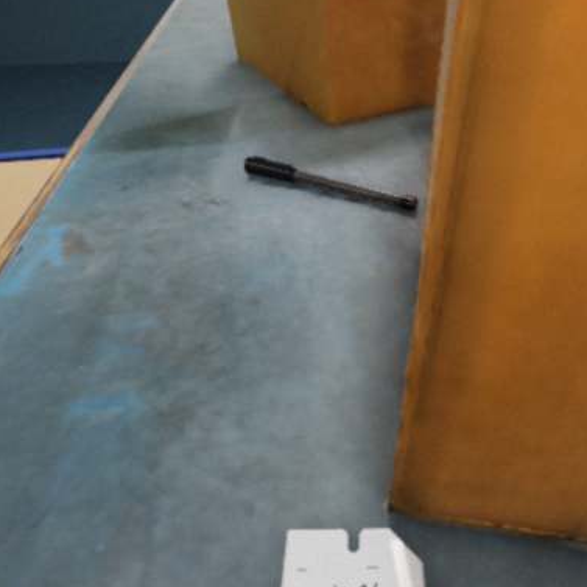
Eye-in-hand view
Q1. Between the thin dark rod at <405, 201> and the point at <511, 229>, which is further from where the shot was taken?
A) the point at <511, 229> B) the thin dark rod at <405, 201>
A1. B

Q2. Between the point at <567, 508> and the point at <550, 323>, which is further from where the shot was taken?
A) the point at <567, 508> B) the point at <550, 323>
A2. A

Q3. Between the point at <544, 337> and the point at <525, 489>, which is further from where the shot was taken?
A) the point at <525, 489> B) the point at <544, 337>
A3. A

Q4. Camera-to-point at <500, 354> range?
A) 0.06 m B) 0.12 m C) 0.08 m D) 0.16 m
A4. C

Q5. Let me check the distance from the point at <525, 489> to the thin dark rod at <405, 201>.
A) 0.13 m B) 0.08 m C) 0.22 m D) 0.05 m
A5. C

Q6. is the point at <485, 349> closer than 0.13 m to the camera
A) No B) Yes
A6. B

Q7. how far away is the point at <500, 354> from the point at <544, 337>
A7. 0.01 m

